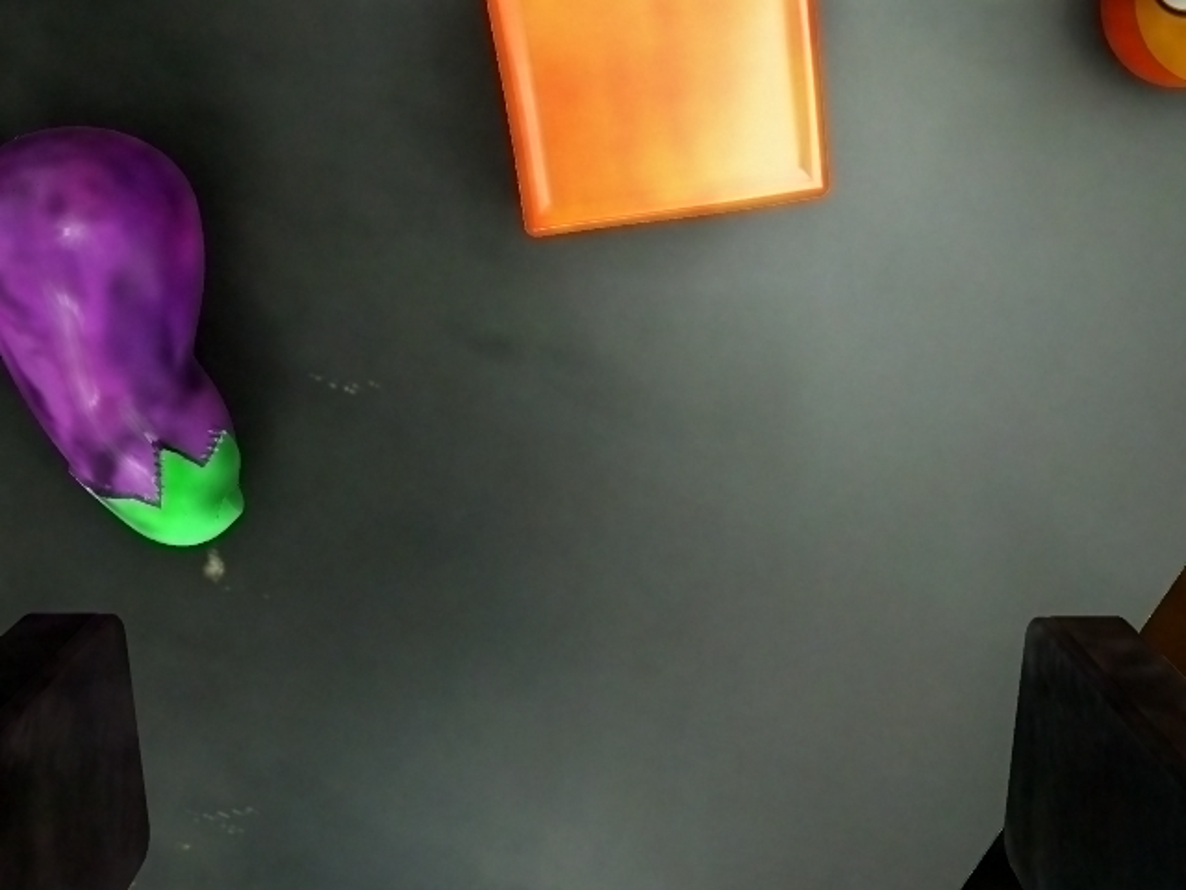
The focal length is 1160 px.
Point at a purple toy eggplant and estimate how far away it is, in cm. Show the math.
Location: (110, 358)
Endpoints: (73, 126), (141, 533)
Size in pixels = sqrt((141 - 73)^2 + (533 - 126)^2) = 413 px
Physical size ≈ 7.1 cm
Distance = focal length * physical size / size in pixels = 1160 * 7.1 / 413 = 19.9 cm
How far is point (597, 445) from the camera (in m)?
0.23
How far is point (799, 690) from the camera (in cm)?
24.9
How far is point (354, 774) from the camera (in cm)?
25.3
